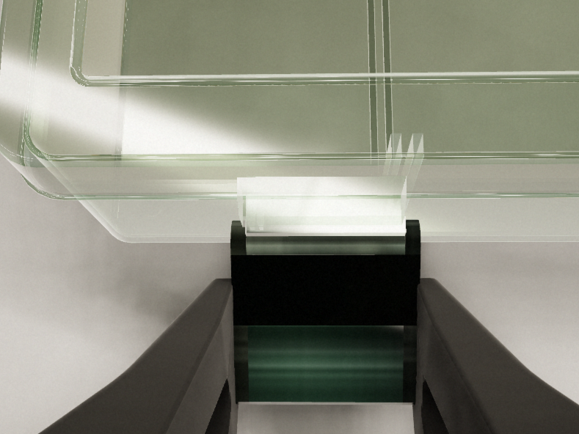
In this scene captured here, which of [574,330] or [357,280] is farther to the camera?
[574,330]

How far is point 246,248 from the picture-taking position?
0.357 feet

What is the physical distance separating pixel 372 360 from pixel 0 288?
6.9 centimetres

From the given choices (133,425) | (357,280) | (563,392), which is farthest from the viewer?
(563,392)

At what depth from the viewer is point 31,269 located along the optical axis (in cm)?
14.1

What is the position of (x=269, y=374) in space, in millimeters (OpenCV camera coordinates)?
(-3, 22, 111)

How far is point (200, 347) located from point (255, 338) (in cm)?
2.4

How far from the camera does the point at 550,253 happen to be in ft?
0.45

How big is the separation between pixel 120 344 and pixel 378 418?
0.04 m

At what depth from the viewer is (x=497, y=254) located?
0.14m

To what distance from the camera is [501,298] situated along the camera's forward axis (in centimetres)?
13.6

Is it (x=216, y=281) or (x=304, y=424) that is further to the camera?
(x=304, y=424)

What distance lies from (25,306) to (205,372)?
6.3 centimetres

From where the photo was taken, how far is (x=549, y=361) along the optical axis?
13.3 centimetres

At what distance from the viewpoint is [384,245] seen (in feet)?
0.35

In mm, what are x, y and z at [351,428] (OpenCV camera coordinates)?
(10, 35, 131)

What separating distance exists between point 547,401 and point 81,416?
43 mm

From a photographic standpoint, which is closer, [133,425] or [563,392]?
[133,425]

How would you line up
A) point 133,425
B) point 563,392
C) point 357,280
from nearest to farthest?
point 133,425 → point 357,280 → point 563,392

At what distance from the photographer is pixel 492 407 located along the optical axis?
72 millimetres

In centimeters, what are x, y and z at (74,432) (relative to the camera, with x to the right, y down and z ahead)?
(-1.9, 1.9, 6.9)

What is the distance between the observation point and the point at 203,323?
9.4 centimetres

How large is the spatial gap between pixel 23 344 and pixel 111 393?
0.220ft
